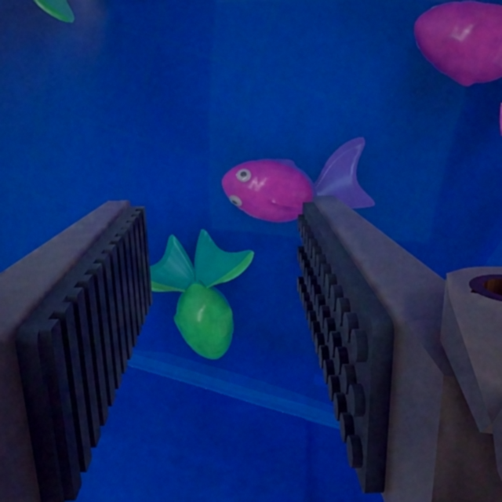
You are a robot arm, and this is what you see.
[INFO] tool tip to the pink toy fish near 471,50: 7 centimeters
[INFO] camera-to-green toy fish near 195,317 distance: 15 centimeters
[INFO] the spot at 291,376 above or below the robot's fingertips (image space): below
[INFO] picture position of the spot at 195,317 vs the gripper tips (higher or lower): lower
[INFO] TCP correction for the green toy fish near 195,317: 1 centimeter left and 3 centimeters down
